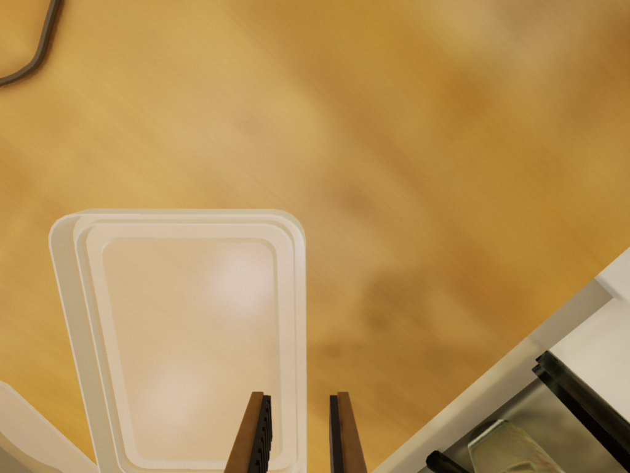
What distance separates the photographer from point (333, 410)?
0.405 ft

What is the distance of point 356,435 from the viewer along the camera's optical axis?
0.367 feet

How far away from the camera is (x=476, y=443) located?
100.6 cm

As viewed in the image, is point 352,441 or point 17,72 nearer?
point 352,441

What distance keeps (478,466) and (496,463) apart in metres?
0.071

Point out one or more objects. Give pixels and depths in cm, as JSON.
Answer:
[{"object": "thin black cable", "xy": [43, 44], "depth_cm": 13.1}]

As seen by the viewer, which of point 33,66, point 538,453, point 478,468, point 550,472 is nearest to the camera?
point 33,66

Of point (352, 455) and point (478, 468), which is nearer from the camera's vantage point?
point (352, 455)

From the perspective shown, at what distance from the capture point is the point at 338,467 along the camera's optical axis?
0.102 meters

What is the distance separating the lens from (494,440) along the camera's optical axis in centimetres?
96.5

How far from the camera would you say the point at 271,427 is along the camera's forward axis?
13.2 cm

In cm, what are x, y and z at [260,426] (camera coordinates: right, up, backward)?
(-1.9, -6.6, -11.6)

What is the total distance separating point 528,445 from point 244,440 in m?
1.140

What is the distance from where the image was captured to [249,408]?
0.123 metres

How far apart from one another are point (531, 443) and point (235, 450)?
116.7 centimetres

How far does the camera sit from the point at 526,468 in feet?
2.789

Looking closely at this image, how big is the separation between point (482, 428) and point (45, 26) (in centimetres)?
127.2

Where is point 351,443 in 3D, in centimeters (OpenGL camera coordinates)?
(1.2, -6.7, -10.9)
